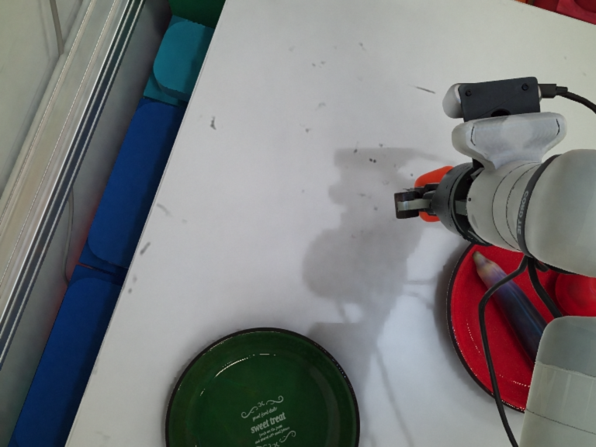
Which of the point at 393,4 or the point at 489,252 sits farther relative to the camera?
the point at 393,4

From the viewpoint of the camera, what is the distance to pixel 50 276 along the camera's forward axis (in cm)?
109.6

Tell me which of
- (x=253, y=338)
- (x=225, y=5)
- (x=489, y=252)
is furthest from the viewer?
(x=225, y=5)

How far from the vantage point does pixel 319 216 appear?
0.807m

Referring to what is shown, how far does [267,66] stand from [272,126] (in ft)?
0.280

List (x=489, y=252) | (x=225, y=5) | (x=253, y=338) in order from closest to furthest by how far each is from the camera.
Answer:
1. (x=253, y=338)
2. (x=489, y=252)
3. (x=225, y=5)

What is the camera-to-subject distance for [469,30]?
2.837ft

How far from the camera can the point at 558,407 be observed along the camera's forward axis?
33.2cm

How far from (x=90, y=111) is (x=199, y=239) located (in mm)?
240

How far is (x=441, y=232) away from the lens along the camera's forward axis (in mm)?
810

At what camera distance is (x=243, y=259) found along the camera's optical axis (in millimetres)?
792

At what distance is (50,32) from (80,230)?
0.444 metres

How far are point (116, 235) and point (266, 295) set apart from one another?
0.330 meters

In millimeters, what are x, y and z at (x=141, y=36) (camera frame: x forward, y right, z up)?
(1166, -291, 349)

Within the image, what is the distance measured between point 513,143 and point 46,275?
0.850 meters

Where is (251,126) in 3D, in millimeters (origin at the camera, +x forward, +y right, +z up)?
(824, -61, 127)

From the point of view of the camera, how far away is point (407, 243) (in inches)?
31.72

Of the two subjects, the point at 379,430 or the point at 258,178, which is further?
the point at 258,178

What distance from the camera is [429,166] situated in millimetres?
826

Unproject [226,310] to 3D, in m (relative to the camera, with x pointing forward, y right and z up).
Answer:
(0.779, -0.089, -0.108)

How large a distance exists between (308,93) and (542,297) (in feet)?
1.655

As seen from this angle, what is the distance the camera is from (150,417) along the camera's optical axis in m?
0.752

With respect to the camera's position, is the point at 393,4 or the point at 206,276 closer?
the point at 206,276
